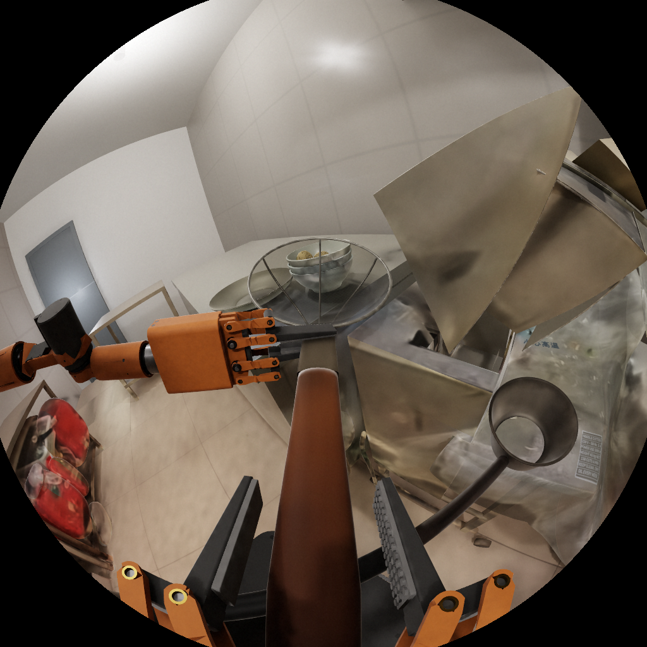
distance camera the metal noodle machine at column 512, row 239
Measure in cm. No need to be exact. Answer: It's 18 cm away.
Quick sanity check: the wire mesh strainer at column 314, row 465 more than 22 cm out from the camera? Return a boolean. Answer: false
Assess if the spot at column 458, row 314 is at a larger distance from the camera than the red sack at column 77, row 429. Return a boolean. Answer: false
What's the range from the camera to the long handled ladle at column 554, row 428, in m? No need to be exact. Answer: Roughly 0.22 m.
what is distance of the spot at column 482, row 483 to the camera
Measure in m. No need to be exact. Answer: The depth is 0.18 m.
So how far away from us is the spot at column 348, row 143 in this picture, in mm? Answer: It's roughly 970 mm from the lens.
